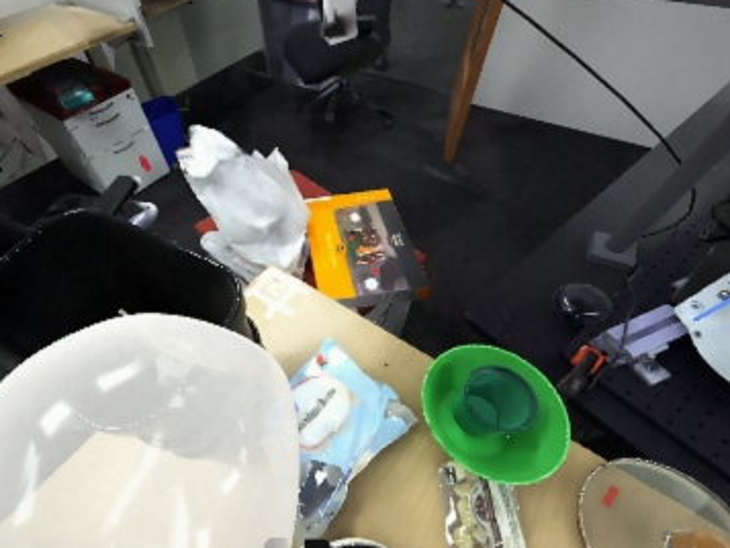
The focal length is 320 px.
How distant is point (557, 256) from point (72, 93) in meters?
1.921

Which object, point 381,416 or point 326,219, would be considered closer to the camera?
point 381,416

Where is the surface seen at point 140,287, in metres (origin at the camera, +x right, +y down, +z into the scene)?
(-0.252, 0.015, 0.311)

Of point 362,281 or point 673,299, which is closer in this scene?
point 673,299

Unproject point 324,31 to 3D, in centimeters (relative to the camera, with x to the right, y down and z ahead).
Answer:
(-4.5, -21.3, 30.3)

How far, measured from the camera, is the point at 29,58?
1.139m

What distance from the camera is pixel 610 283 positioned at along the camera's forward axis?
65.5 cm

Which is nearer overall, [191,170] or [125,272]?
[125,272]

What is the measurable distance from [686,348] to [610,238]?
0.669ft

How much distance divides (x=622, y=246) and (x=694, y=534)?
0.437 metres

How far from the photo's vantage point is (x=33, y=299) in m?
0.219

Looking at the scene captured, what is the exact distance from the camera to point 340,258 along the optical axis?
797 millimetres

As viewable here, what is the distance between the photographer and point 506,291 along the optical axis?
62.3 centimetres

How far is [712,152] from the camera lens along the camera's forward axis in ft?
1.723

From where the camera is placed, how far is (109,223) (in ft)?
0.772

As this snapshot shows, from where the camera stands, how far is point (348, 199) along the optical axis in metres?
0.939

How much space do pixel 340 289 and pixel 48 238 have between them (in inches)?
21.88
